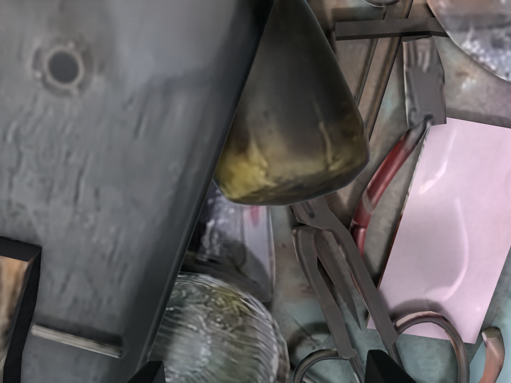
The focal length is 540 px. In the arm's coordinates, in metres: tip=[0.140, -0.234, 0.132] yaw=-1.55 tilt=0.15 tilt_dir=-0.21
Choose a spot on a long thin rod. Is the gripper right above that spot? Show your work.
Long thin rod: pixel (371, 122)
Going straight down, the gripper lands at: (255, 185)
Offset right in the picture ~ 0.052 m
Offset up in the picture ~ 0.028 m
Picture right, in the arm's axes = (cos(yaw), sin(yaw)) = (cos(-1.55), sin(-1.55)) = (0.021, -1.000)
Picture up, in the arm's axes = (-sin(yaw), cos(yaw)) = (1.000, 0.021)
Move = offset right * picture right + offset up * picture up = 0.052 * (0.021, -1.000) + 0.028 * (1.000, 0.021) = (0.029, -0.051) m
New position = tip + move = (0.140, -0.234) + (0.029, -0.051) = (0.169, -0.285) m
Length of the move = sqrt(0.029**2 + (-0.051)**2) = 0.059 m
Lined up (within 0.02 m)? 0.059 >= 0.02, so no
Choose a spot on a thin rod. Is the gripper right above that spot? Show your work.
Thin rod: pixel (360, 95)
Going straight down, the gripper lands at: (255, 185)
Offset right in the picture ~ 0.046 m
Offset up in the picture ~ 0.040 m
Picture right, in the arm's axes = (cos(yaw), sin(yaw)) = (cos(-1.55), sin(-1.55)) = (0.021, -1.000)
Picture up, in the arm's axes = (-sin(yaw), cos(yaw)) = (1.000, 0.021)
Move = offset right * picture right + offset up * picture up = 0.046 * (0.021, -1.000) + 0.040 * (1.000, 0.021) = (0.041, -0.045) m
New position = tip + move = (0.140, -0.234) + (0.041, -0.045) = (0.181, -0.279) m
Length of the move = sqrt(0.041**2 + (-0.045)**2) = 0.061 m
Lined up (within 0.02 m)? 0.061 >= 0.02, so no
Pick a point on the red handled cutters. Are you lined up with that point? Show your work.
Red handled cutters: pixel (431, 91)
Going straight down, the gripper lands at: (255, 185)
Offset right in the picture ~ 0.074 m
Offset up in the picture ~ 0.042 m
Picture right, in the arm's axes = (cos(yaw), sin(yaw)) = (cos(-1.55), sin(-1.55)) = (0.021, -1.000)
Picture up, in the arm's axes = (-sin(yaw), cos(yaw)) = (1.000, 0.021)
Move = offset right * picture right + offset up * picture up = 0.074 * (0.021, -1.000) + 0.042 * (1.000, 0.021) = (0.044, -0.073) m
New position = tip + move = (0.140, -0.234) + (0.044, -0.073) = (0.184, -0.307) m
Length of the move = sqrt(0.044**2 + (-0.073)**2) = 0.085 m
Lined up (within 0.02 m)? 0.085 >= 0.02, so no
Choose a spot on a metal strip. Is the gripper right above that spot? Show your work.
Metal strip: pixel (364, 28)
Going straight down, the gripper lands at: (255, 185)
Offset right in the picture ~ 0.045 m
Offset up in the picture ~ 0.067 m
Picture right, in the arm's axes = (cos(yaw), sin(yaw)) = (cos(-1.55), sin(-1.55)) = (0.021, -1.000)
Picture up, in the arm's axes = (-sin(yaw), cos(yaw)) = (1.000, 0.021)
Move = offset right * picture right + offset up * picture up = 0.045 * (0.021, -1.000) + 0.067 * (1.000, 0.021) = (0.068, -0.044) m
New position = tip + move = (0.140, -0.234) + (0.068, -0.044) = (0.208, -0.278) m
Length of the move = sqrt(0.068**2 + (-0.044)**2) = 0.081 m
Lined up (within 0.02 m)? 0.081 >= 0.02, so no
